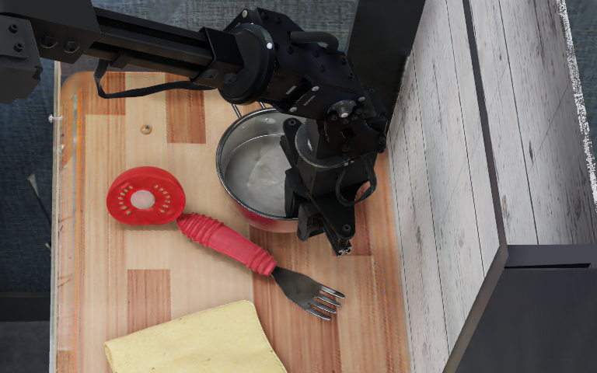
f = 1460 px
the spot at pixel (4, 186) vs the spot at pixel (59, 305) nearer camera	spot at pixel (59, 305)
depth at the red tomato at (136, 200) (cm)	106.8
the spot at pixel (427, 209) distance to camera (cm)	99.3
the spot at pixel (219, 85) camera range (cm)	86.1
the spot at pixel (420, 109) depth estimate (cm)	102.1
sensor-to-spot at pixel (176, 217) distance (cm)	108.2
